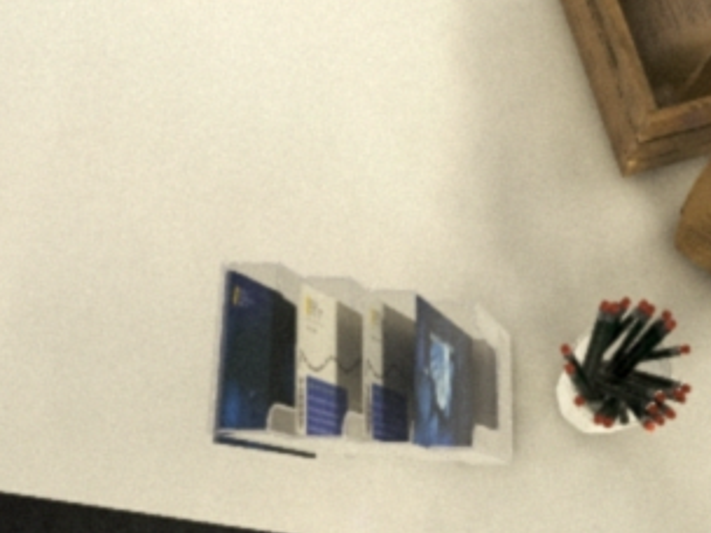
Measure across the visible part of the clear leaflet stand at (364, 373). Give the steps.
Physical span ≈ 12.5 cm
Endpoints: (357, 457), (372, 290)
Apparent span = √((372 − 357)² + (457 − 290)²) = 168 px
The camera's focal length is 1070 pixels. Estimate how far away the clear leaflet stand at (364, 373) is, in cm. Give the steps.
Distance from the camera = focal length × physical span ÷ apparent span = 1070 × 12.5 ÷ 168 = 79.6 cm
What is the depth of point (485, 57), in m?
1.034
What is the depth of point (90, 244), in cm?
95.6
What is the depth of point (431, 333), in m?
0.797
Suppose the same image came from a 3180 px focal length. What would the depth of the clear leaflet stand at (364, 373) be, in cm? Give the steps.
Distance from the camera = focal length × physical span ÷ apparent span = 3180 × 12.5 ÷ 168 = 236.6 cm
